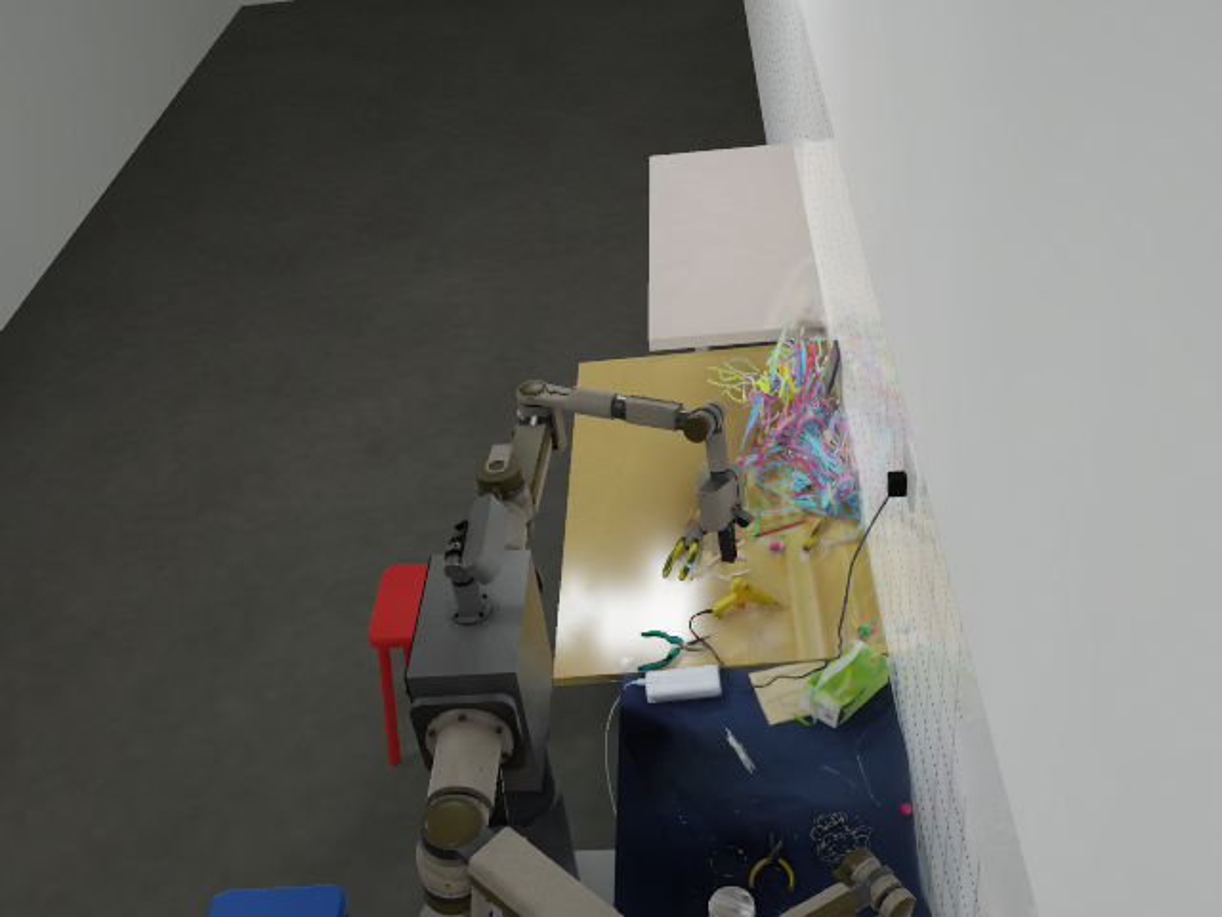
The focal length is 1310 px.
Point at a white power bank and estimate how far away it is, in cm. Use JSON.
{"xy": [676, 681], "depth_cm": 267.5}
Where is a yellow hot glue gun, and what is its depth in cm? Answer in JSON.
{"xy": [755, 593], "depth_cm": 279.9}
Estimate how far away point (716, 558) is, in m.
2.99
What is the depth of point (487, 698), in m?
1.89
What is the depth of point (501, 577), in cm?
206.0
